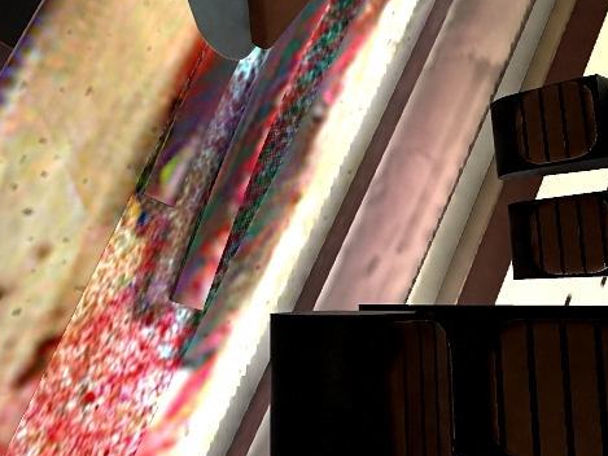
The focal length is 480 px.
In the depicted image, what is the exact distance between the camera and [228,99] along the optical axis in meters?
0.17

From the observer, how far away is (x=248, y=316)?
171 mm

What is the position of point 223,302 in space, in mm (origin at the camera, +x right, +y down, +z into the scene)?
(-29, 26, 167)

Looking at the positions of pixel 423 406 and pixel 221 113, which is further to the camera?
pixel 221 113

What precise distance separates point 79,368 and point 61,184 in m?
0.06

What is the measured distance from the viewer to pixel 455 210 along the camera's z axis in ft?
0.62

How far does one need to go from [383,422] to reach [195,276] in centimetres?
11.7

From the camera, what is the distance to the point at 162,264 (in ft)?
0.51

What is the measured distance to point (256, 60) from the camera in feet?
0.56

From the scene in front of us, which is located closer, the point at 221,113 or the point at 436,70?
the point at 221,113

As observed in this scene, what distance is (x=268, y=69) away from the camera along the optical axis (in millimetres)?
166

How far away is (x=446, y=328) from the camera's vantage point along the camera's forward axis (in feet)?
0.25

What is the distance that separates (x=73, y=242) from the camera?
14.4 centimetres

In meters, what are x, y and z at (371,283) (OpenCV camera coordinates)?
(0.023, 0.020, 0.175)

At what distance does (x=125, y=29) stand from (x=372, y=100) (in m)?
0.10

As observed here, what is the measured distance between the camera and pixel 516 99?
0.12 metres

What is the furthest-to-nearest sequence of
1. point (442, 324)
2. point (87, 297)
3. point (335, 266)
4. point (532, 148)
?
1. point (335, 266)
2. point (87, 297)
3. point (532, 148)
4. point (442, 324)

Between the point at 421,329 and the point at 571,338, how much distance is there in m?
0.02

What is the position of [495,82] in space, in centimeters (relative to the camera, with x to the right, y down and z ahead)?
(7.4, -5.7, 20.0)

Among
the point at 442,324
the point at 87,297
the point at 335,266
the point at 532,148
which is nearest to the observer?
the point at 442,324

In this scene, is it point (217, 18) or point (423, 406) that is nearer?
point (423, 406)

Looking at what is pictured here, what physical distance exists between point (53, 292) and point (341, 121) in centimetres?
11.9
